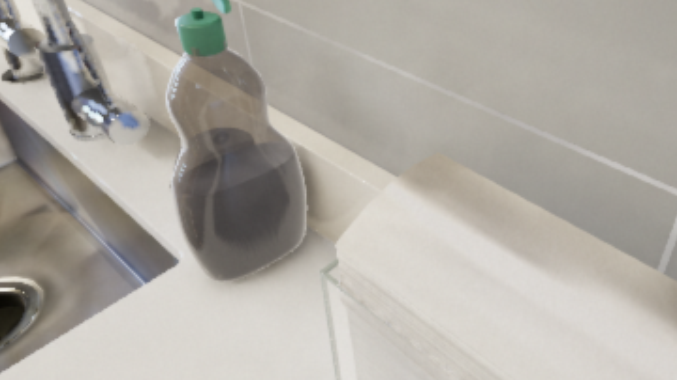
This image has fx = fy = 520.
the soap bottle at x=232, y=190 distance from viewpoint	17.6 inches
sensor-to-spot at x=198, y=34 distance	14.7 inches
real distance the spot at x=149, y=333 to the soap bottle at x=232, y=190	5.0 inches
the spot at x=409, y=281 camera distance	9.6 inches
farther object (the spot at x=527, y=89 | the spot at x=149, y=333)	the spot at x=149, y=333
